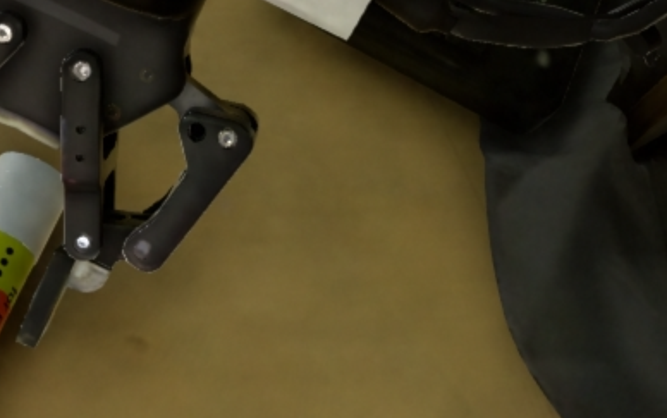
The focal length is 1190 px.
1. camera to point (650, 42) distance pls
Round it. Don't use digits.
thirty-two centimetres
2. What's the depth to point (313, 112)? Round it. Don't use digits.
fifty centimetres
3. From where this photo was taken, how far away is point (652, 221)? Round it. Don't use digits.
fifty-one centimetres
4. Using depth, how far is point (652, 221) from point (313, 112)? Round it. Don't use digits.
fifteen centimetres
5. From the camera, how far is point (367, 399)? Round it. Don't use digits.
forty-six centimetres
